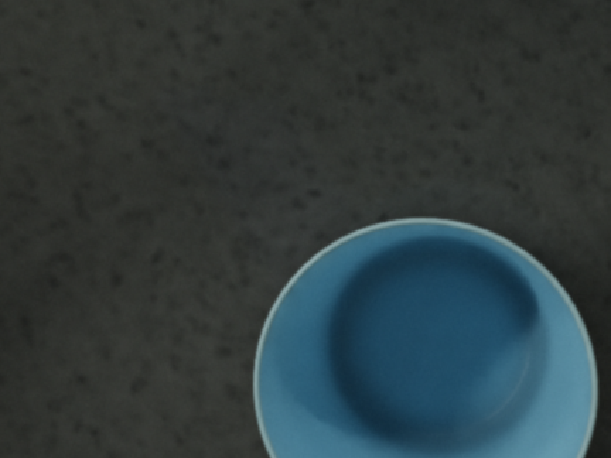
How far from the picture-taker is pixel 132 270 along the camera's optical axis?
558 mm

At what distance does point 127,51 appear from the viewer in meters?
0.554

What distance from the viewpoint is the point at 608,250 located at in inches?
21.45

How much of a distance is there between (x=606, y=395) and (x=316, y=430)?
86 millimetres

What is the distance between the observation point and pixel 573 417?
19.05 inches

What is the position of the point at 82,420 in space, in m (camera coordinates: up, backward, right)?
(-0.054, -0.563, -0.063)

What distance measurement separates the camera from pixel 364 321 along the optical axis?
0.548 meters

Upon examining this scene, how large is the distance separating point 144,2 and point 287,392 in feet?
0.404

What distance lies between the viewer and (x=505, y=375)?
546 millimetres

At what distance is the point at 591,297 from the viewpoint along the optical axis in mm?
546

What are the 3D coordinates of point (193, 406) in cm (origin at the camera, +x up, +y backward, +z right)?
(-5.0, -55.9, -3.1)

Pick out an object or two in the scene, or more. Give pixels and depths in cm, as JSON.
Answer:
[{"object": "blue cup", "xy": [389, 392], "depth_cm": 54.9}]

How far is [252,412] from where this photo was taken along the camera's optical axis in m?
0.558
